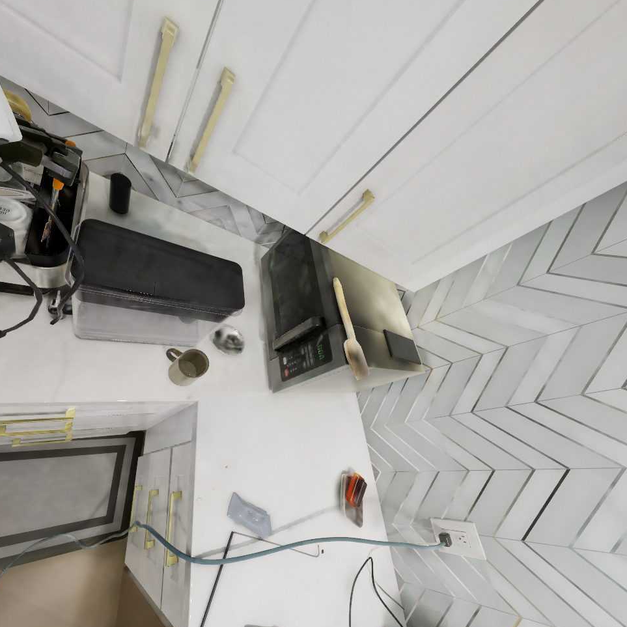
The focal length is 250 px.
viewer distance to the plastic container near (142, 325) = 514 mm
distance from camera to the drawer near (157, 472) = 801 mm
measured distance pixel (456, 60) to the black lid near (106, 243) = 588 mm
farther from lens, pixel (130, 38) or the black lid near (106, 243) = The black lid near (106, 243)
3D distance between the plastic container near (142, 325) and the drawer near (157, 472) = 609 mm
